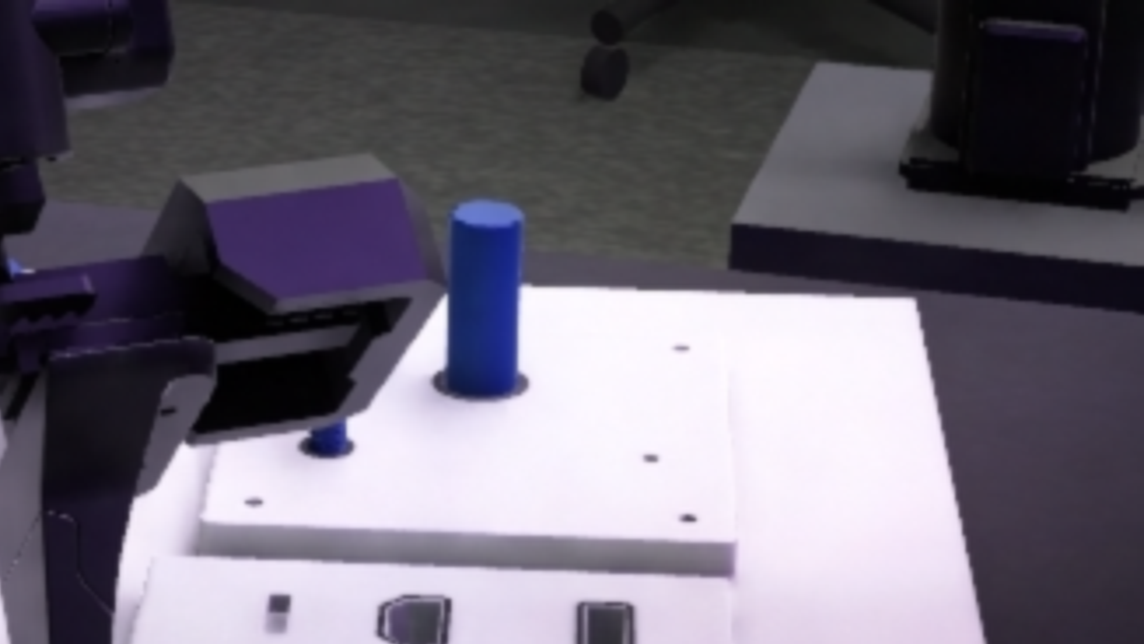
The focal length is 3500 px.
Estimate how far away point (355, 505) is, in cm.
73.0
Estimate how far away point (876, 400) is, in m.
0.800
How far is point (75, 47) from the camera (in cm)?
50.8
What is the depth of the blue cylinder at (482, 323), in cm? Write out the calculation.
Physical span ≈ 4.4 cm
Endpoints: (481, 398), (486, 199)
Span in pixels = sqrt((486 - 481)^2 + (398 - 199)^2) = 199 px
Distance = focal length * physical span / span in pixels = 3500 * 4.4 / 199 = 77.4 cm
